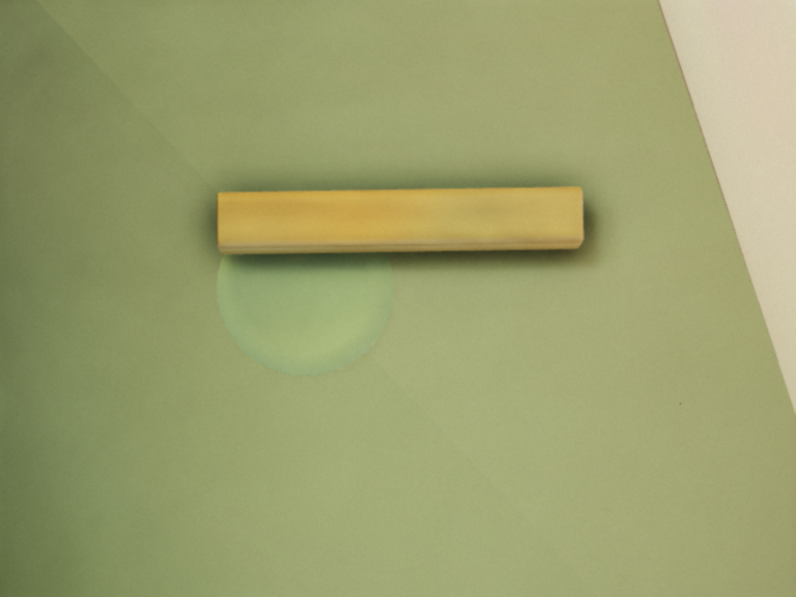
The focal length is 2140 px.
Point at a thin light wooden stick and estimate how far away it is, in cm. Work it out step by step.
Position in the image: (447, 215)
Endpoints: (216, 223), (583, 217)
Size in the image = sqrt((583 - 216)^2 + (223 - 217)^2) = 367 px
Physical size: about 6.9 cm
Depth = focal length * physical size / size in the image = 2140 * 6.9 / 367 = 40.2 cm
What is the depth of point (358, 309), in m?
0.41
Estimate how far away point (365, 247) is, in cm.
40.4
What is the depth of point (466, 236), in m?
0.40
